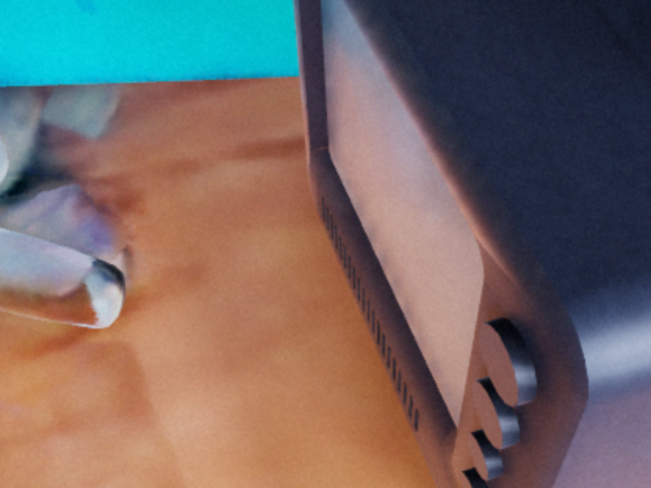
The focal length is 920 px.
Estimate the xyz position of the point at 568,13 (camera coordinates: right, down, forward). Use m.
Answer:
(0.055, -0.052, 0.211)

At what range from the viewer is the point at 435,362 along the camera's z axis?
0.274 metres

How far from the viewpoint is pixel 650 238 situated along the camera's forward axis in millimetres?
173

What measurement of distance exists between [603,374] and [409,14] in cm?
9.5

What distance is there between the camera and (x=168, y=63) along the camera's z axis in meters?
0.420

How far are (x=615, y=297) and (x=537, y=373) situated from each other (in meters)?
0.024

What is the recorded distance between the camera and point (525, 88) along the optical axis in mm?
198

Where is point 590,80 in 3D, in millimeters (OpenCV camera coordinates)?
(56, -34, 198)

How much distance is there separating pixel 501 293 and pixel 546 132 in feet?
0.112

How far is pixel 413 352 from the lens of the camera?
0.297 m

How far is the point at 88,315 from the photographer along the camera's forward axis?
13.11 inches

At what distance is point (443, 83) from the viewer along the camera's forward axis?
0.657 ft

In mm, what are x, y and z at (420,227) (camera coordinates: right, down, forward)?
(25, -4, 244)

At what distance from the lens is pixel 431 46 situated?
207 mm

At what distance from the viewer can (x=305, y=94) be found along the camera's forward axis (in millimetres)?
326

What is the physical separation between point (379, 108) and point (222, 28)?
0.174 metres
